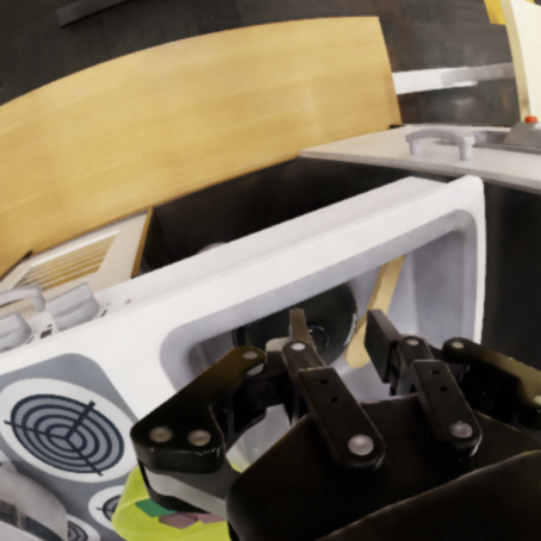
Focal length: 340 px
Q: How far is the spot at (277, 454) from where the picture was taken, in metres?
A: 0.072 m
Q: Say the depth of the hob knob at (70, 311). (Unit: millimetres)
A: 212 mm
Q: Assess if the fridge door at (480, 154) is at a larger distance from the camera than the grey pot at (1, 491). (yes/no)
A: yes
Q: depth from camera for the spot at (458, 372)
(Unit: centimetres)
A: 11.2 cm
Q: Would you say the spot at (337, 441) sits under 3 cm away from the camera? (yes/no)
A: no
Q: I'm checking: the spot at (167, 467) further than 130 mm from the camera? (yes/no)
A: no
